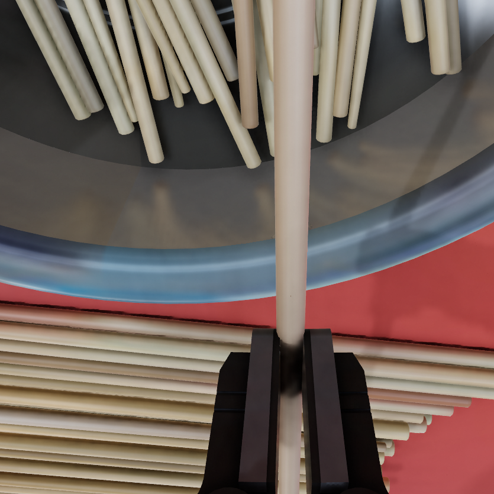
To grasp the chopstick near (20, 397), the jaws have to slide left.
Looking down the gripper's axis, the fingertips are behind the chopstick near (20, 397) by 48 mm.
